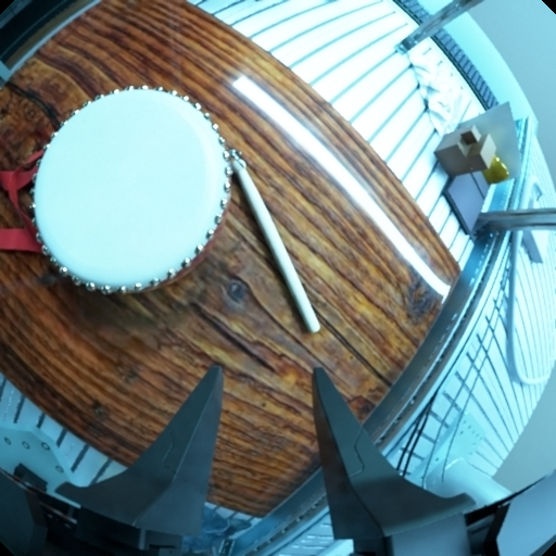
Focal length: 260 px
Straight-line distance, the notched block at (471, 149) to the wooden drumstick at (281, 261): 384 mm.
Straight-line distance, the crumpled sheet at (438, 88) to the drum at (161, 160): 516 mm.
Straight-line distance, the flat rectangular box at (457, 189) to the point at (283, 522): 676 mm.
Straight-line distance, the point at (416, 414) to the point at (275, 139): 437 mm.
